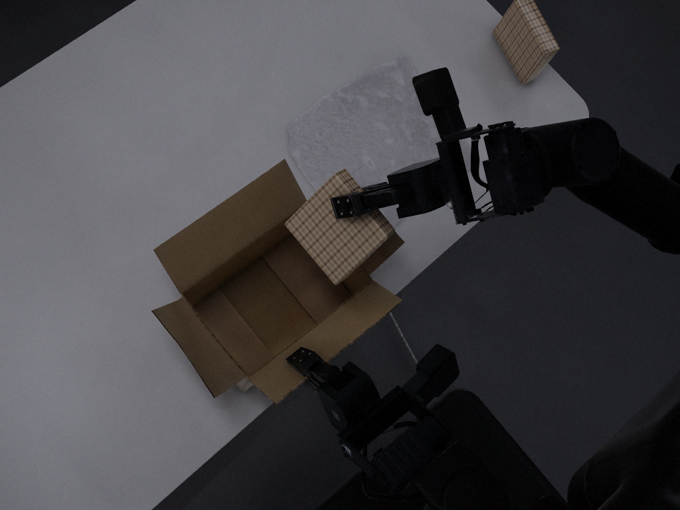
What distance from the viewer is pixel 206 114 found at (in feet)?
4.855

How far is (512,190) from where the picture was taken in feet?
3.514

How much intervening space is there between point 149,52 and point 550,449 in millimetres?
1326

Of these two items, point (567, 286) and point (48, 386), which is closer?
point (48, 386)

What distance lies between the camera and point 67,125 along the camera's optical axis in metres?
1.430

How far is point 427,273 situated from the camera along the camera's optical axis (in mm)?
2342

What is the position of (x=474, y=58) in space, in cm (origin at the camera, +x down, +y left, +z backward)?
(-31.9, -21.8, -160.7)

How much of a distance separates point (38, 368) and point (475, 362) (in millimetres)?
1219

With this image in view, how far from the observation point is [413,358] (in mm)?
2241

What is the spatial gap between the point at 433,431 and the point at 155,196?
56.0cm

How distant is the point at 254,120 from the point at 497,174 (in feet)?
1.703

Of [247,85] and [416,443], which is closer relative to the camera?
[416,443]

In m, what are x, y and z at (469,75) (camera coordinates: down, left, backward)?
(-0.289, -0.208, -1.594)

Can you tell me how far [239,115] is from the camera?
149.0 centimetres

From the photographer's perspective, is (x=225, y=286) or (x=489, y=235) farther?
(x=489, y=235)

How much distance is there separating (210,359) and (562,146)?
0.500 m

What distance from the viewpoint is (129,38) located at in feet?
4.902

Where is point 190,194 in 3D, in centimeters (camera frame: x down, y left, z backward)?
(-8.8, 21.7, -143.4)

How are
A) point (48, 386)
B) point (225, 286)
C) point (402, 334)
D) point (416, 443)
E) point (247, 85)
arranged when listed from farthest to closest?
1. point (402, 334)
2. point (247, 85)
3. point (225, 286)
4. point (48, 386)
5. point (416, 443)

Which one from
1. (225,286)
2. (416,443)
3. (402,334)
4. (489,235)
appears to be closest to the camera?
(416,443)

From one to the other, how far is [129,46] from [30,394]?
538mm

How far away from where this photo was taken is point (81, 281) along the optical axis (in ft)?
4.469

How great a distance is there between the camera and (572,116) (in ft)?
5.278
